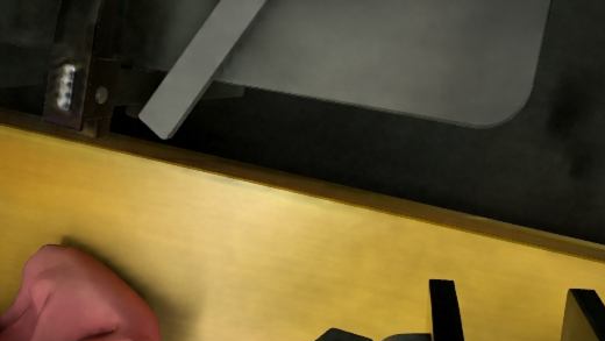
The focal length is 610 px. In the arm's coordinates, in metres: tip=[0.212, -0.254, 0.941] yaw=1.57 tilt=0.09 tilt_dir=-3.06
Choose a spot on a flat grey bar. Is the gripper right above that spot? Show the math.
Flat grey bar: at (184, 82)
Spot straight below the gripper: (432, 114)
Gap right in the picture ≈ -0.130 m
Gap up in the picture ≈ 0.057 m
Picture right, in the arm's axes = (cos(yaw), sin(yaw)) = (cos(1.57), sin(1.57)) = (0.001, 1.000)
Picture up, in the arm's axes = (-sin(yaw), cos(yaw)) = (-1.000, 0.001)
Move = gap right * picture right + gap up * picture up = -0.130 * (0.001, 1.000) + 0.057 * (-1.000, 0.001) = (-0.057, -0.130) m
New position = tip + move = (0.212, -0.254) + (-0.057, -0.130) = (0.155, -0.384) m
Distance to move = sqrt((-0.057)^2 + (-0.130)^2) = 0.142 m
Lined up (within 0.02 m)? 0.142 >= 0.02, so no
